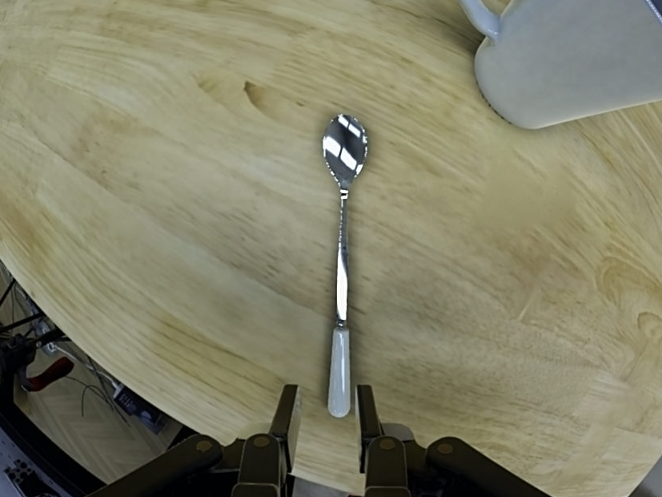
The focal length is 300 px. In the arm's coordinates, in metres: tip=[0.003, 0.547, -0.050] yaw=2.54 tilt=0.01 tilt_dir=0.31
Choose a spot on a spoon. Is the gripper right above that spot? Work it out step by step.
Spoon: pixel (343, 167)
Going straight down, the gripper lands at: (330, 356)
Gap right in the image ≈ 0.008 m
Gap up in the image ≈ 0.110 m
Image right, in the arm's axes = (cos(yaw), sin(yaw)) = (cos(2.54), sin(2.54)) = (-0.824, 0.566)
Image up, in the arm's axes = (-sin(yaw), cos(yaw)) = (-0.566, -0.824)
Move = gap right · image right + gap up · image up = 0.008 · (-0.824, 0.566) + 0.110 · (-0.566, -0.824) = (-0.069, -0.086) m
Target = tip + move = (0.003, 0.547) + (-0.069, -0.086) = (-0.066, 0.461) m
Distance to move = √((-0.069)² + (-0.086)²) = 0.110 m
Lined up (within 0.02 m)? 0.110 ≥ 0.02, so no
